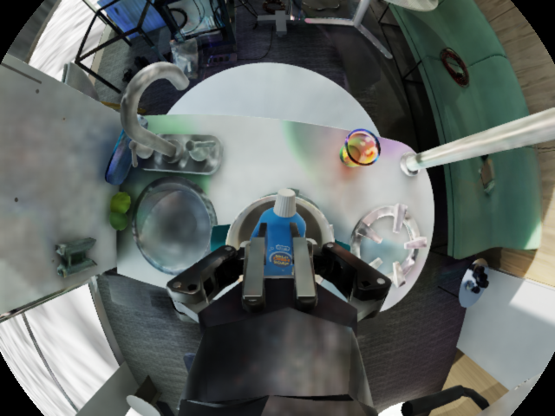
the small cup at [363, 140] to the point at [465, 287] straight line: 182.3 centimetres
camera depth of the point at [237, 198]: 32.0 centimetres
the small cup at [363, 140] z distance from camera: 28.5 centimetres
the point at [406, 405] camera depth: 5.1 centimetres
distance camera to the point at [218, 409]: 3.8 centimetres
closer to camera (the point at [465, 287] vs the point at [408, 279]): The point at [408, 279]
